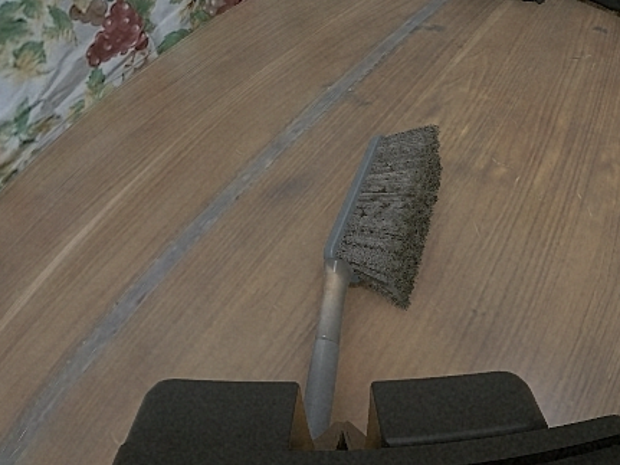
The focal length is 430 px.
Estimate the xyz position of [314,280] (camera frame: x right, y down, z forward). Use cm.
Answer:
(0.3, 3.2, 29.1)

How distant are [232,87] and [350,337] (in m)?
0.302

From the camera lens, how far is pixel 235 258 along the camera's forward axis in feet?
1.021

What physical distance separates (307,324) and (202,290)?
82 millimetres

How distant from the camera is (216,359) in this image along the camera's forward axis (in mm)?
268

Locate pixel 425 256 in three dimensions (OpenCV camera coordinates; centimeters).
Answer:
(7.8, 1.7, 28.8)

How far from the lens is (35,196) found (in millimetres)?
396

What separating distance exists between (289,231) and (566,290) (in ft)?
0.661

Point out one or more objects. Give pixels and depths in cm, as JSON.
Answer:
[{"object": "grey brush", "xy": [396, 189], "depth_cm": 28.1}]

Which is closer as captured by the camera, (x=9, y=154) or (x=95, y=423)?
(x=95, y=423)

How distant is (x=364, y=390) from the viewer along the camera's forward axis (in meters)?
0.242

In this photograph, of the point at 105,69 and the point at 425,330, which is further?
the point at 105,69

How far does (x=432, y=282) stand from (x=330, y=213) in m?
0.093

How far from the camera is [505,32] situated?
443mm

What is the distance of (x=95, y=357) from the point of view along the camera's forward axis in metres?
0.280

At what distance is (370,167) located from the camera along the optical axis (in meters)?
0.294

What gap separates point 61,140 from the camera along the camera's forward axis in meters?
0.445

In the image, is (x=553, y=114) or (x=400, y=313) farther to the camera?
(x=553, y=114)
